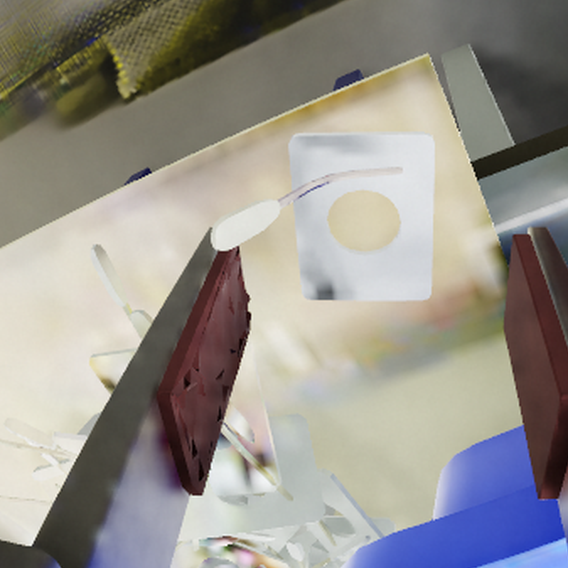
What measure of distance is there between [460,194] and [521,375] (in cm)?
4.4

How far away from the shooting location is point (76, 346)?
0.558 feet

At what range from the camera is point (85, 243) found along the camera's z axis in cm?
15.1

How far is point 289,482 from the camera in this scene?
0.526 ft

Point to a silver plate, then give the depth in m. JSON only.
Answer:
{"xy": [373, 167], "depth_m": 0.127}

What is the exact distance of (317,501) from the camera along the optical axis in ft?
0.520

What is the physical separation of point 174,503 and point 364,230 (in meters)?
0.073

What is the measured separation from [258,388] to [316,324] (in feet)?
0.070

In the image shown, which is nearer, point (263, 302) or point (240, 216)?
point (240, 216)

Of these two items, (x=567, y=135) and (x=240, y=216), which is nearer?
(x=240, y=216)

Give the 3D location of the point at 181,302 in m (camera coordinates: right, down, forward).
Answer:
(-0.016, 0.003, 0.099)

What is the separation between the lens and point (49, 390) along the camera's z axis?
0.598 ft

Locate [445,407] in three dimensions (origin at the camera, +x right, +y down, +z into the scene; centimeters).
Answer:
(4.1, 3.2, 16.2)

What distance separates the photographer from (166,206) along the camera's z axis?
0.142 metres

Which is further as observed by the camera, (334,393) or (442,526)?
(334,393)

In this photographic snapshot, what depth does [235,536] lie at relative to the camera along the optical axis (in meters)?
0.181

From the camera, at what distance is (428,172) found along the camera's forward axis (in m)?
0.125

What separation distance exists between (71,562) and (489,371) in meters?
0.118
